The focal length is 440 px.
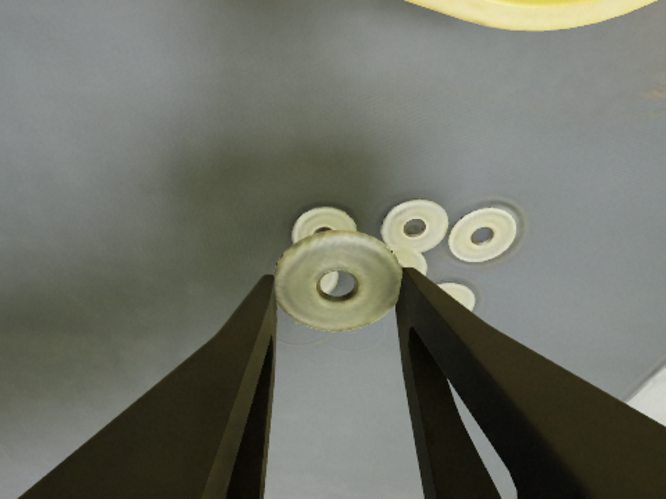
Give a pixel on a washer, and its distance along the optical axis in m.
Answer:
[385,279], 0.108 m

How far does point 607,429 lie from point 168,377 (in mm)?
55

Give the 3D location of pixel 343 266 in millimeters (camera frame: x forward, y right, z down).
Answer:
(106, 2, 4)

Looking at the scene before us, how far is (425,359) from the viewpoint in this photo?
3.92 inches

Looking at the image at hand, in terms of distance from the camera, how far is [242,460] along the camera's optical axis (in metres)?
0.089

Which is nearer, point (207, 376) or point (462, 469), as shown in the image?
point (207, 376)

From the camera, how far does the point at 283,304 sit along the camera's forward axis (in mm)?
112

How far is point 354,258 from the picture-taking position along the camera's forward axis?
10.4cm

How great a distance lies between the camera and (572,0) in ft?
0.323

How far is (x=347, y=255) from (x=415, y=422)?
40 millimetres

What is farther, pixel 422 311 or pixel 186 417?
pixel 422 311

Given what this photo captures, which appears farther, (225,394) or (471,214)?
(471,214)

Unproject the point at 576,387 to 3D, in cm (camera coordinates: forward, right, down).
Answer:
(5.9, 3.1, 1.8)

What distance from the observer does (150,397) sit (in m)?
0.058

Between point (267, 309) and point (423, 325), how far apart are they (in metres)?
0.032

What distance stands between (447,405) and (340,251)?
4.0cm

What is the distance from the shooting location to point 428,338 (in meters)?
0.087

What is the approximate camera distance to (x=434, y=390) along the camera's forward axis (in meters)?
0.096
